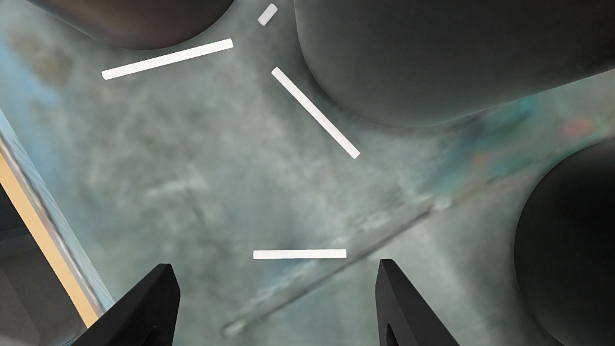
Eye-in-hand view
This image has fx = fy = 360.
Find the distance between the white rod near (339, 254) and the camera. Measure in millimetres. Digits only.
Answer:
152
Find the distance between the spot at pixel (458, 112) and the camera. Measure in millimetres. Digits only.
Answer:
106
Find the distance between the spot at pixel (274, 13) and the camera. Measure in millimetres. Digits only.
Answer:
151
Find the distance between the spot at pixel (387, 323) and the camera. Measure in millimetres. Digits only.
Answer:
86
